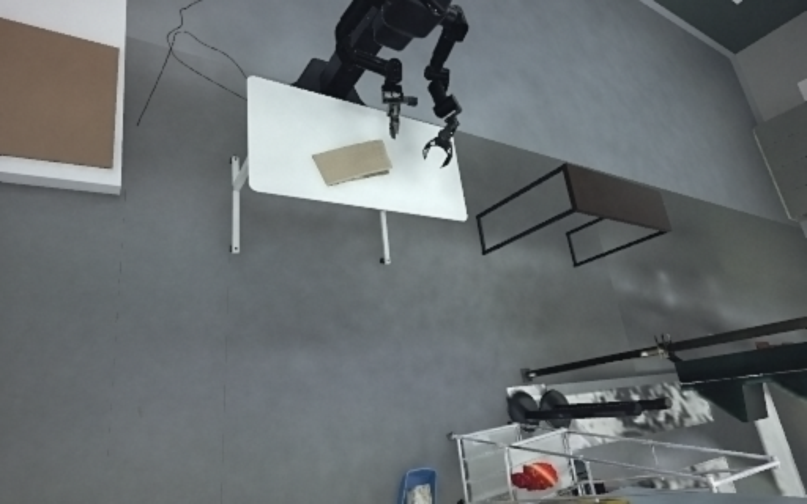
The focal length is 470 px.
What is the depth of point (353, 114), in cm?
242.8
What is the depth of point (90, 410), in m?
2.070
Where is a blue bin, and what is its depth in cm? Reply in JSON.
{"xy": [410, 478], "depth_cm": 275.0}
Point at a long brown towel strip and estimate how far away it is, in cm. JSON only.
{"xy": [357, 166], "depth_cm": 228.9}
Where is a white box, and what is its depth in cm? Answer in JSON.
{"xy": [57, 13], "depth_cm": 247.8}
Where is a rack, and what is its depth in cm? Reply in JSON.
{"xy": [557, 454], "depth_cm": 227.0}
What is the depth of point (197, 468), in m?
2.209
